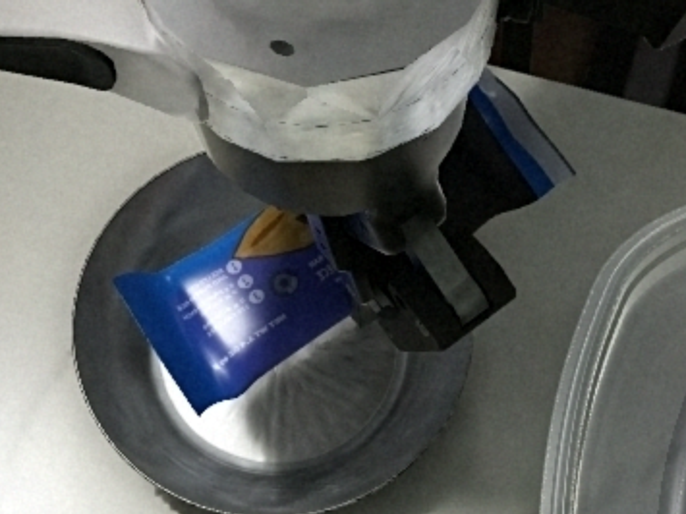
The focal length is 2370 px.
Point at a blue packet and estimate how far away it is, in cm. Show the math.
Location: (269, 298)
Edge pixels: (207, 245), (276, 366)
Size in pixels = √((276 − 207)² + (366 − 245)²) = 139 px
True size ≈ 4.4 cm
Distance = focal length × true size ÷ size in pixels = 2370 × 4.4 ÷ 139 = 75.0 cm
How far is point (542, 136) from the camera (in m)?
0.739
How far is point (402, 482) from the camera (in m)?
0.802
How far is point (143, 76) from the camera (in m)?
0.545
